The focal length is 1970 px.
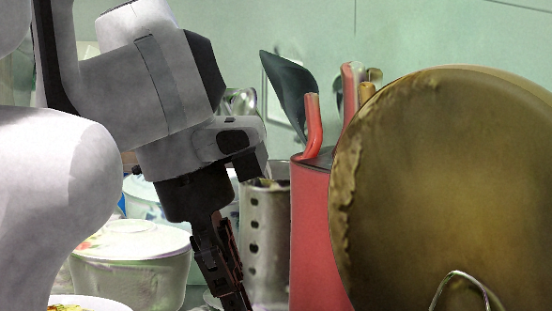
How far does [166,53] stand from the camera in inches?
73.38

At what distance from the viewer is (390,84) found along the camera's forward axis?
2.085 metres

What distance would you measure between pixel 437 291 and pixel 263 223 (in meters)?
0.368

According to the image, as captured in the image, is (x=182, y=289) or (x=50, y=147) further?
(x=182, y=289)

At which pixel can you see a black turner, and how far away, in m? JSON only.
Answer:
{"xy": [287, 81], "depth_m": 2.364}

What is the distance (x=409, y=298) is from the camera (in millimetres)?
2123

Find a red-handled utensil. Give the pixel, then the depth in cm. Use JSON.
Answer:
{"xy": [312, 122], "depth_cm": 231.5}

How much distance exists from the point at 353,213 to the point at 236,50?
590 millimetres

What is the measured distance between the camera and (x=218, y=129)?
1.963 metres

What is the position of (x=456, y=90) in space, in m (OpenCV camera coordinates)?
(0.186, -0.067, 2.032)

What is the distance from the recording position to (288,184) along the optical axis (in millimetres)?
2385

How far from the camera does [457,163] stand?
2.051 meters

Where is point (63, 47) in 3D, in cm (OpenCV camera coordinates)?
(-19.5, -9.9, 180.7)

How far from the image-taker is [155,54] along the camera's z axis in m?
1.864

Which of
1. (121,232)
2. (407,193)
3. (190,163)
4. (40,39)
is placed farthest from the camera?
(121,232)

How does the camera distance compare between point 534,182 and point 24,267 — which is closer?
point 24,267

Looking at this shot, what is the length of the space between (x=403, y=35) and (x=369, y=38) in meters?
0.071

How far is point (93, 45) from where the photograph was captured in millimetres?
2833

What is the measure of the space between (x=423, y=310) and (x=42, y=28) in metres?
0.568
